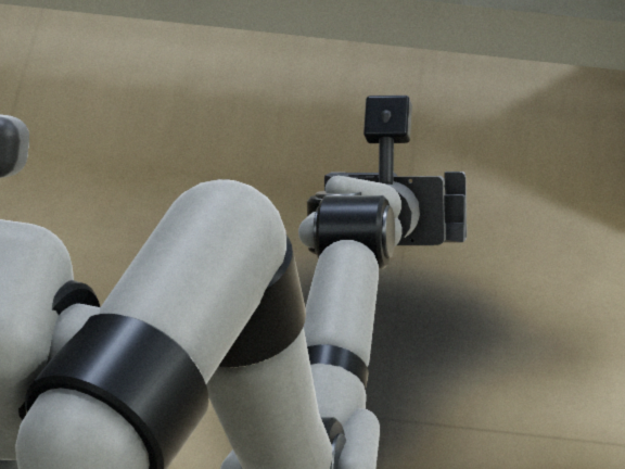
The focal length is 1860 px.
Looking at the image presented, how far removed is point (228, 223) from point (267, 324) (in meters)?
0.079

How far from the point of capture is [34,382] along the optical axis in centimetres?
111.2

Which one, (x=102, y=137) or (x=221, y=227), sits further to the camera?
(x=102, y=137)

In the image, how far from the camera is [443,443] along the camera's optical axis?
260.2cm

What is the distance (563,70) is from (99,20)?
775 mm

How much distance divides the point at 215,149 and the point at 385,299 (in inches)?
15.34

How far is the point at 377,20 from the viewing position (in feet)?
9.250

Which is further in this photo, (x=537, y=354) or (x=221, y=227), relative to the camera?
(x=537, y=354)

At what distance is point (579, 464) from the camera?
2.588 metres

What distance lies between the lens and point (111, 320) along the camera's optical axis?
1124 millimetres

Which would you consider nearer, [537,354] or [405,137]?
[405,137]

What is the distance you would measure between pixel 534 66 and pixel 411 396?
27.64 inches

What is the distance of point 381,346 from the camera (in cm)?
270.4

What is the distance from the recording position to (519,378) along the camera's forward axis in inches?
105.41

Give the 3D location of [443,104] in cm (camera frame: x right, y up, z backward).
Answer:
(21.2, 21.0, -301.6)

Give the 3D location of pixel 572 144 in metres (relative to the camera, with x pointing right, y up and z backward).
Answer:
(0.415, 0.143, -2.970)

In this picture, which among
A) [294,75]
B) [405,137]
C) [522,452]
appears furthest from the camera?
[294,75]

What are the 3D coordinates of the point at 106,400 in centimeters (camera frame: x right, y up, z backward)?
(-11.9, -9.6, -108.4)

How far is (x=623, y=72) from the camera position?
10.100ft

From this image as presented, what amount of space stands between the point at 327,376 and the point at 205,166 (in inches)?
57.58

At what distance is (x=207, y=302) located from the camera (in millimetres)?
1149

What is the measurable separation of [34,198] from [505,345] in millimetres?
753

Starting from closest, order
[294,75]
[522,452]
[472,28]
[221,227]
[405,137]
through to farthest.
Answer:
[221,227] → [405,137] → [522,452] → [472,28] → [294,75]
